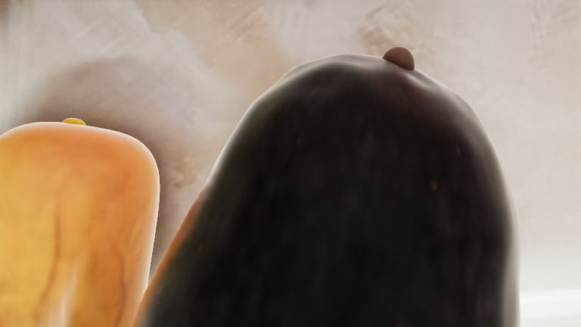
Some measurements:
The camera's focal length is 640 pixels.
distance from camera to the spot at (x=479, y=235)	65 millimeters.
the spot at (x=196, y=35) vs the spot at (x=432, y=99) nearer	The spot at (x=432, y=99).
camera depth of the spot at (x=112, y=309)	136 millimeters.
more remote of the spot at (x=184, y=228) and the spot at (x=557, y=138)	The spot at (x=557, y=138).
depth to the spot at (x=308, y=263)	62 millimeters.
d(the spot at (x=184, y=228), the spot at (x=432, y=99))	33 millimeters.
